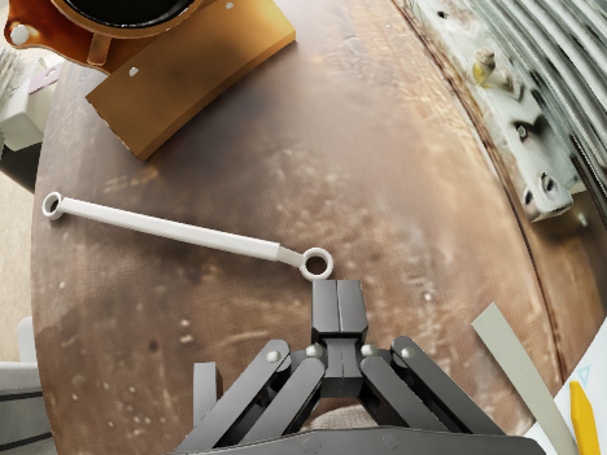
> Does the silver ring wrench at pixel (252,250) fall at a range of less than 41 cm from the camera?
yes
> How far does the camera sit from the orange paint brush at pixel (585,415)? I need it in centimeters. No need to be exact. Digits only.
15
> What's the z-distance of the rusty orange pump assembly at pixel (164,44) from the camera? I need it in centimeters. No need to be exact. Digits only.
21
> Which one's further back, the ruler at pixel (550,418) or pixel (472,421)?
ruler at pixel (550,418)
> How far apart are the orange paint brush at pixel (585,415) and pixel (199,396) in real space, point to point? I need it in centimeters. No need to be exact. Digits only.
27
